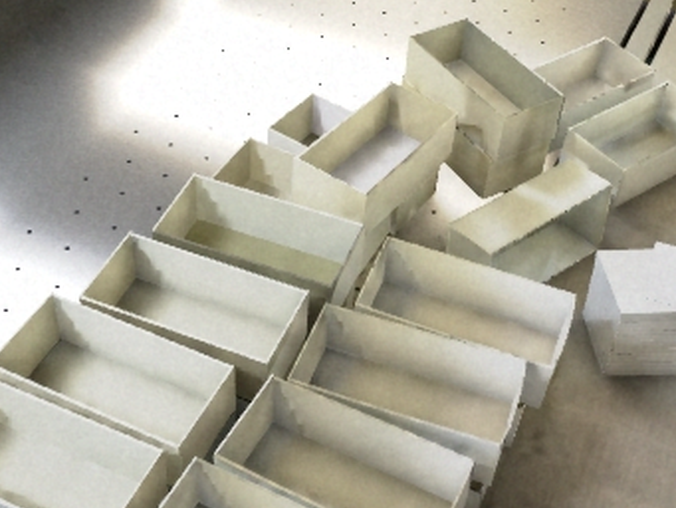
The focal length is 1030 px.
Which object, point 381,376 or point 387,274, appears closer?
point 381,376

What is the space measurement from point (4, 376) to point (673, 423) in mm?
526

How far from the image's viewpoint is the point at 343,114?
3.404 feet

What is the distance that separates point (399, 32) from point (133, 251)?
1.749ft

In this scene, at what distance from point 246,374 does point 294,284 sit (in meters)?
0.09

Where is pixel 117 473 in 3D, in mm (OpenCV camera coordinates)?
(-154, 153, 722)

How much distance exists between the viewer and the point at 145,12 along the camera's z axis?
1.23m

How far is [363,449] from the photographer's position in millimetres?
728

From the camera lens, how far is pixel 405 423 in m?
0.71

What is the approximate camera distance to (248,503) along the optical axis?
26.59 inches

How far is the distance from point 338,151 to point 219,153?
15.9 cm

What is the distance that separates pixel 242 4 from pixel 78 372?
0.62m

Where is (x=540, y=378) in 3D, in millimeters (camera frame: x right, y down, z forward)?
(149, 91, 756)

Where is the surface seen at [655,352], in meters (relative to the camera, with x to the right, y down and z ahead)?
(0.267, 0.082, 0.859)

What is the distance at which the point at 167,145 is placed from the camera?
1.06 m

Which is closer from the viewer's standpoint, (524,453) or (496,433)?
(496,433)

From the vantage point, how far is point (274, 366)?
75.7 centimetres

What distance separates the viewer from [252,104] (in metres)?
1.11

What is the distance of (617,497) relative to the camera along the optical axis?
2.601 feet

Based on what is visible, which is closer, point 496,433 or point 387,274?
point 496,433

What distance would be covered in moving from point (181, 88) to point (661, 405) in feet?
1.98
